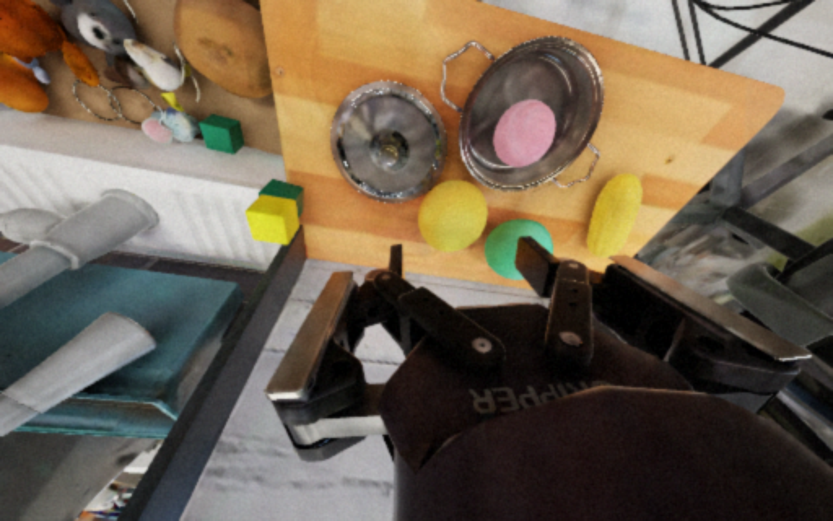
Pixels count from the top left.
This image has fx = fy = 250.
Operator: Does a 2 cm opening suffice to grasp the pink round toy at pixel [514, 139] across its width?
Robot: No
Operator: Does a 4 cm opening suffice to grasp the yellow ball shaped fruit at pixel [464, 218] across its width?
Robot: No
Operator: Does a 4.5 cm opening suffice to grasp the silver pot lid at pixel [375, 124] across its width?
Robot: No
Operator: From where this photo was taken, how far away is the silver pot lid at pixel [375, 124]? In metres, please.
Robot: 0.206
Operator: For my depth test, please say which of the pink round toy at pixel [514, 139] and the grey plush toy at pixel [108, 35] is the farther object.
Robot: grey plush toy
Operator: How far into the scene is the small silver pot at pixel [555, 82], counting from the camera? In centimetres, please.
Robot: 18.9
